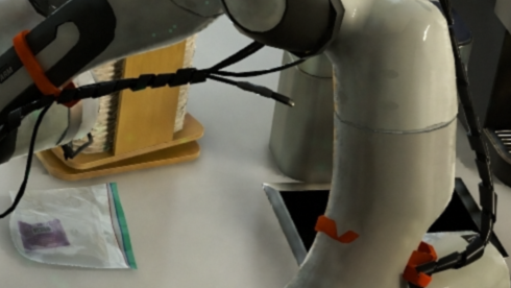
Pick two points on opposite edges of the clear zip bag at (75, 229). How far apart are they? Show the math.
Physical span ~ 15.4 cm
Opposite edges: (11, 235), (127, 225)
Span in the image = sqrt((127 - 11)**2 + (235 - 225)**2) = 116 px
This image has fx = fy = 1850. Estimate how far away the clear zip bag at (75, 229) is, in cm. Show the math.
Depth = focal length * physical span / span in the image = 1850 * 15.4 / 116 = 245.6 cm
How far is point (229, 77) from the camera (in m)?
2.748
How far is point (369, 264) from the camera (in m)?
1.642
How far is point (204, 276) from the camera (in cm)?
231.3
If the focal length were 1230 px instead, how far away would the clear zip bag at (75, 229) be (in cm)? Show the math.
Depth = focal length * physical span / span in the image = 1230 * 15.4 / 116 = 163.3 cm
